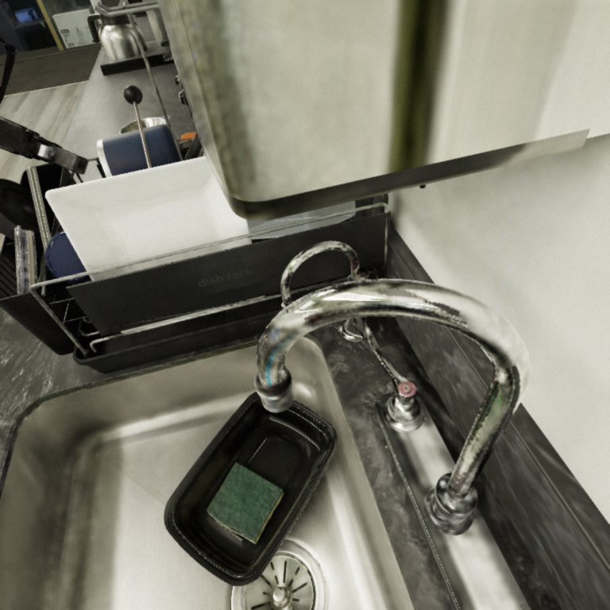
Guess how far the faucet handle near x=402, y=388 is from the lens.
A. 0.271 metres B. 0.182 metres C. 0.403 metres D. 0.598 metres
C.
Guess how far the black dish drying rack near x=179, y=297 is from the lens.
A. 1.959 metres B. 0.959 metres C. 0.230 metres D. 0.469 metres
D.
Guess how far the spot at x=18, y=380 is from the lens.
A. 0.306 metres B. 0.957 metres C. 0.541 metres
C.
